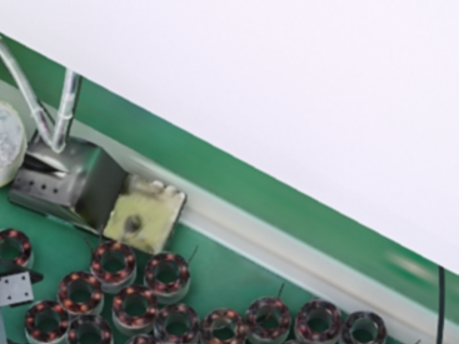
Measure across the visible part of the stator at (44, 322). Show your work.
Real span: about 4.5 cm
Endpoints: (25, 317), (70, 329)
Apparent span = sqrt((70 - 25)^2 + (329 - 317)^2) = 47 px
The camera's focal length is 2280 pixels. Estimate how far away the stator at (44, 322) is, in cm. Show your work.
Distance = focal length * real span / apparent span = 2280 * 4.5 / 47 = 218.3 cm
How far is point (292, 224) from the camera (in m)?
2.294
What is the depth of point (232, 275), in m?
2.279
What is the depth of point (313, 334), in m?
2.227
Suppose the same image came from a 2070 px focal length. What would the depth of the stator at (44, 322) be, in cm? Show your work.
Distance = focal length * real span / apparent span = 2070 * 4.5 / 47 = 198.2 cm
